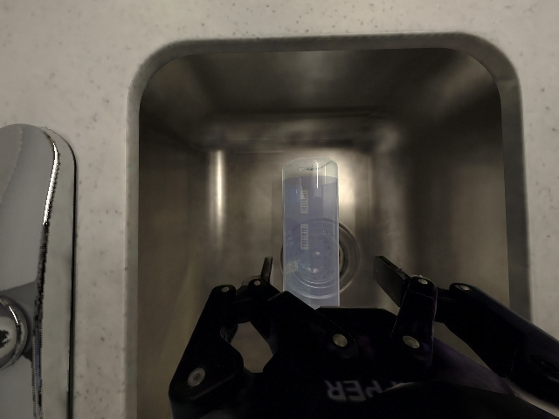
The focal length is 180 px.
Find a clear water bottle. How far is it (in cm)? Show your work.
Pixel: (316, 202)
Edges: (283, 233), (338, 232)
Size in the image = sqrt((338 - 283)^2 + (233 - 232)^2) = 55 px
Real size ≈ 6.6 cm
Depth = focal length * real size / size in the image = 180 * 6.6 / 55 = 21.6 cm
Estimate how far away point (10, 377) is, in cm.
10.1
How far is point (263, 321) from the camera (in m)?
0.11
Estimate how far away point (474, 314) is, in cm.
9.7
